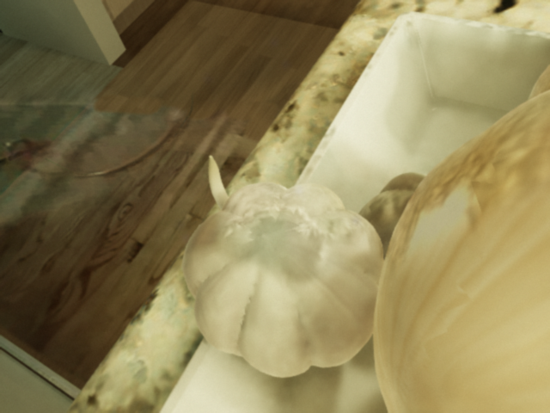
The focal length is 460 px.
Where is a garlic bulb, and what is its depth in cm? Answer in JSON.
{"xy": [320, 263], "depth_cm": 9.9}
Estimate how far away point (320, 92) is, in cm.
23.4
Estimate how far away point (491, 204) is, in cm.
6.1
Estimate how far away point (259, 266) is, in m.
0.10
